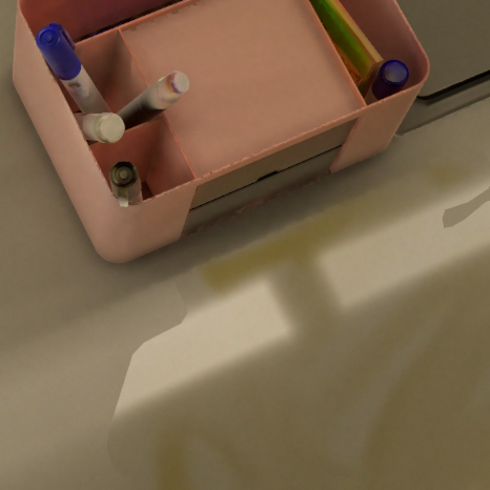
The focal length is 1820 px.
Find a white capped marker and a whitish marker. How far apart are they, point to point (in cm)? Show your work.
White capped marker: at (96, 130), depth ≈ 92.3 cm
Whitish marker: at (163, 93), depth ≈ 93.9 cm
Offset across the image ≈ 4.0 cm
Depth offset = 93.9 - 92.3 = 1.6 cm
Distance = sqrt(offset across the image^2 + depth offset^2) = sqrt(4.0^2 + 1.6^2) = 4.3 cm
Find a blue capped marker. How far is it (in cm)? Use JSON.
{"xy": [93, 104], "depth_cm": 101.2}
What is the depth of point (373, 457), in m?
1.026
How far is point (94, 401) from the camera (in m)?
1.020
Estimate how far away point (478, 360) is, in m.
1.051
